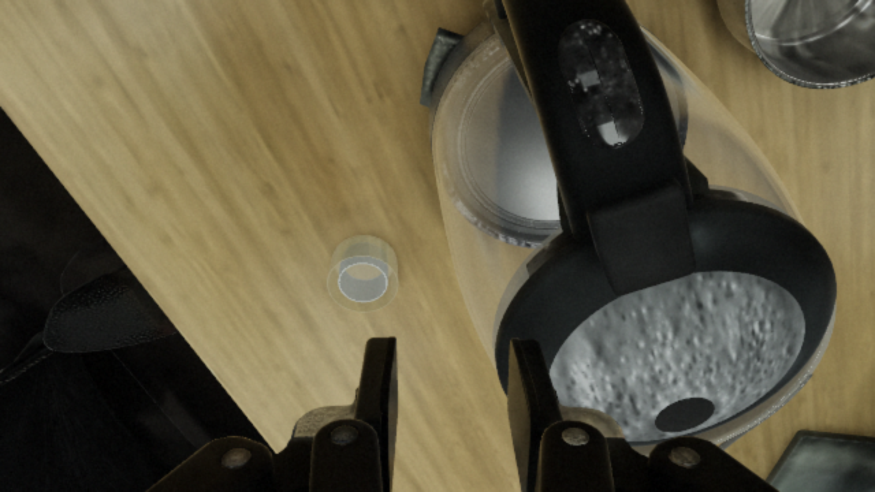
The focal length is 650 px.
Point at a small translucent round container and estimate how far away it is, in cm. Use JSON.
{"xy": [375, 279], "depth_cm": 48.7}
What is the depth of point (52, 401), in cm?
77.4
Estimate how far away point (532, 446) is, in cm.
12.9
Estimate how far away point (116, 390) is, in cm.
155.1
